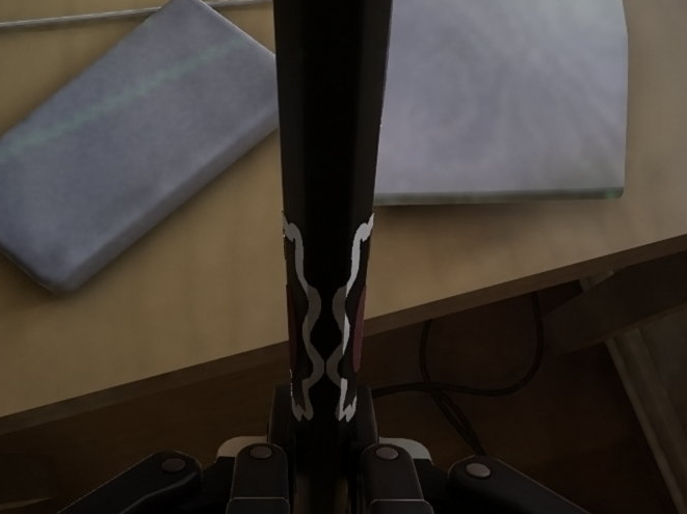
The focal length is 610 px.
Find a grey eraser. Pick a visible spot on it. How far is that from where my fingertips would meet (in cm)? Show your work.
Where the fingertips would meet: pixel (321, 414), depth ≈ 18.3 cm
Grey eraser: pixel (162, 130), depth ≈ 19.7 cm
Ahead = object depth − fingertip depth = 19.7 − 18.3 = 1.4 cm
Right of the fingertips ≈ -5.1 cm
Down from the fingertips ≈ -8.8 cm
Distance = √(ahead² + right² + down²) = √(1.4² + (-5.1)² + (-8.8)²) = 10.3 cm
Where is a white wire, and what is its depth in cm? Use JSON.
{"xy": [142, 11], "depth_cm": 22.6}
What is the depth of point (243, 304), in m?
0.20
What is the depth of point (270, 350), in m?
0.20
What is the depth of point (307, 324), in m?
0.11
